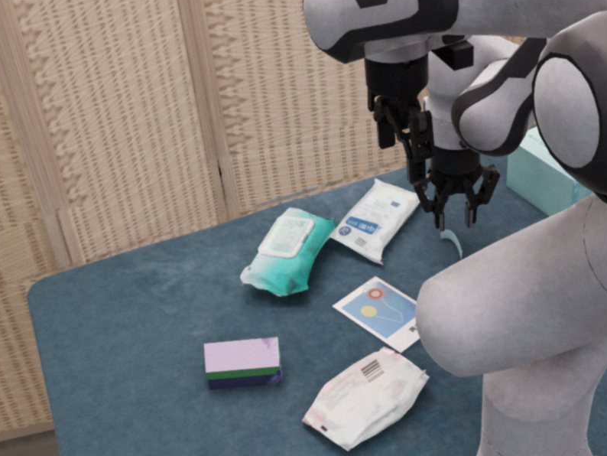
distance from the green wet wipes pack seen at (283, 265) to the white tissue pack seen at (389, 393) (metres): 0.30
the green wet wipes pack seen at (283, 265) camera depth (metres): 1.36
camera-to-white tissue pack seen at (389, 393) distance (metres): 1.15
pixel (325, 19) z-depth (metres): 0.82
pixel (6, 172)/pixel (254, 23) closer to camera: pixel (6, 172)
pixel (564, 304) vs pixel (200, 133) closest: pixel (564, 304)
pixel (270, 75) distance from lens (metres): 2.09
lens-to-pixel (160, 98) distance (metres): 1.97
